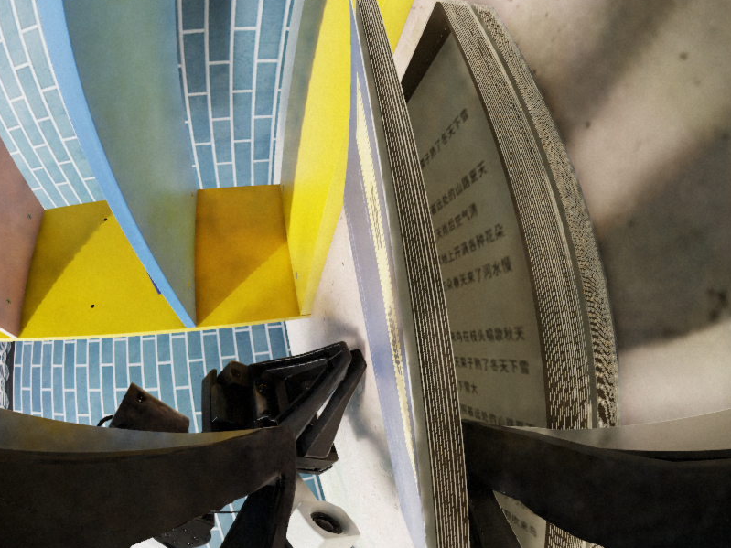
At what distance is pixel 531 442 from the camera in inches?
1.26

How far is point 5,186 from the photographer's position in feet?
0.723

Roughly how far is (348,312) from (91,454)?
8.19 inches

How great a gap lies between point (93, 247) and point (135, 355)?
0.446 metres

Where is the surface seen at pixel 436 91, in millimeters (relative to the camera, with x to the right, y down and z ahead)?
(20, -52, 83)

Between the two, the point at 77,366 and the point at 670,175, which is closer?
the point at 670,175

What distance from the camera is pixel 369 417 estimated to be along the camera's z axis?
20.7 cm

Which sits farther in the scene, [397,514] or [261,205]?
[261,205]

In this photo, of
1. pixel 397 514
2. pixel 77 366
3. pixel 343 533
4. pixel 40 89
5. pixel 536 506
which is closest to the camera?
pixel 536 506

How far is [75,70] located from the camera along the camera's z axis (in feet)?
0.245

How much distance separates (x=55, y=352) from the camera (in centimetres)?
57.2

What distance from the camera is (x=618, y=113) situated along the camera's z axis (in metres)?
0.042

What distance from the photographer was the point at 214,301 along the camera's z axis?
0.350 m

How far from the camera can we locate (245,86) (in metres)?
0.485

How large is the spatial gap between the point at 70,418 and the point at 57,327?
0.519 meters

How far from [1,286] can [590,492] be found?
0.493m

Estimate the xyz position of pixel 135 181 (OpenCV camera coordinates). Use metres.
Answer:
(-0.141, -0.054, 0.162)

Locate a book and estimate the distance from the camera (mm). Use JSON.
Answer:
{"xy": [453, 150], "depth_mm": 81}
